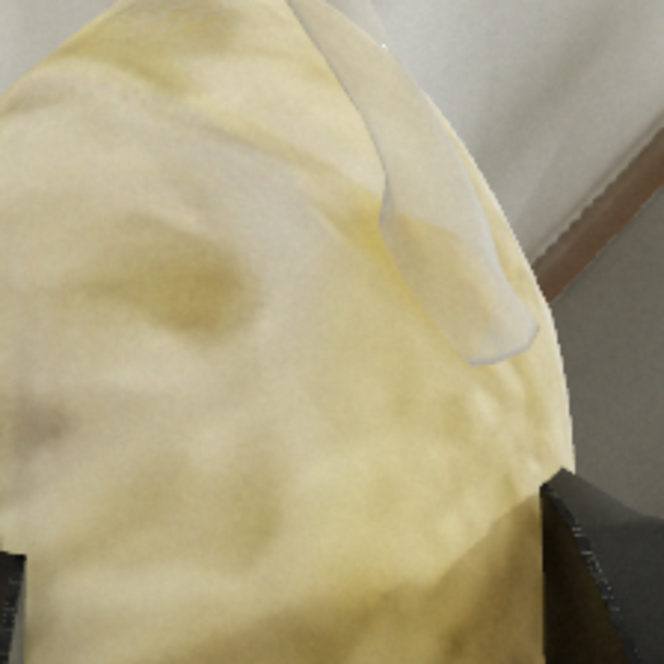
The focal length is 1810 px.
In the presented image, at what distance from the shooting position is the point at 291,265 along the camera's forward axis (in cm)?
17.9

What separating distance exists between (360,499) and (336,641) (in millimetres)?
14

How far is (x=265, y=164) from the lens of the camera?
185mm

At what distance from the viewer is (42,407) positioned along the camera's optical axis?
0.17 metres

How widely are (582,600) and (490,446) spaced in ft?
0.07

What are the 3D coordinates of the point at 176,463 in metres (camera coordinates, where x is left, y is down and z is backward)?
(0.015, 0.012, -0.169)

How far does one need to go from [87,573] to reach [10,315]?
1.07 inches

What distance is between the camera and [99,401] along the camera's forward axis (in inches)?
6.74

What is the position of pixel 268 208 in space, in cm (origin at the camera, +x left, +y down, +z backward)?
(0.6, -1.2, -18.2)

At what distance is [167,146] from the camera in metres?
0.18

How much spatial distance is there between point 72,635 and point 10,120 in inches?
2.26

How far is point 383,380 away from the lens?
0.585ft

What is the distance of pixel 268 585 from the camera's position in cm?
16.7

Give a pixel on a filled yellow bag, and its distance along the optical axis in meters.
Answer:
[294,280], 0.178 meters

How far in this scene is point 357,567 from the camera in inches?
6.74
